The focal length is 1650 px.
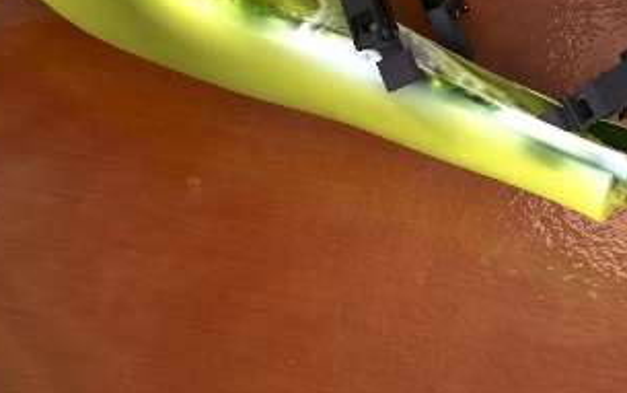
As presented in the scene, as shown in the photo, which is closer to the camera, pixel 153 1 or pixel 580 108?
pixel 580 108

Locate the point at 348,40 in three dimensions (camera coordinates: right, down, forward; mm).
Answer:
(18, -80, 849)

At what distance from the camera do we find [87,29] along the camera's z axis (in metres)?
0.924

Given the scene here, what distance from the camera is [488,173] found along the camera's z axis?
0.844m

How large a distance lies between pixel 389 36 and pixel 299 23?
57 millimetres

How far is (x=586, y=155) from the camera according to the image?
0.809 m

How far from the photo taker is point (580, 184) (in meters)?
0.813

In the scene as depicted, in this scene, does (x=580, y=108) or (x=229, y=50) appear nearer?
(x=580, y=108)

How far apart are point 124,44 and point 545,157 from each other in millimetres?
246

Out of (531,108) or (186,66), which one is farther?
(186,66)

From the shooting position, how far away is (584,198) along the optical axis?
0.816 m

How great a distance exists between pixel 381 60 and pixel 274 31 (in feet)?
0.199

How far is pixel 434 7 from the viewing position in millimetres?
902

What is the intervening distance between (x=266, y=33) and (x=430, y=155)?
10.6 cm

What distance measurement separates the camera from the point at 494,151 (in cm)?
83.0

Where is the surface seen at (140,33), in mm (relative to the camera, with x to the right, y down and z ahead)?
(-93, -88, 894)

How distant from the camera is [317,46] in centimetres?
85.3

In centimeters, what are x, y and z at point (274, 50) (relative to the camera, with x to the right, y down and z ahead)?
(-2.0, -7.6, 86.0)

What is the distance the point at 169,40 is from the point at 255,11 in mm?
53

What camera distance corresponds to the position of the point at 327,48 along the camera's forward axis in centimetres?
85.1

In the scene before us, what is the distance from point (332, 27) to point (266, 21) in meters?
0.035
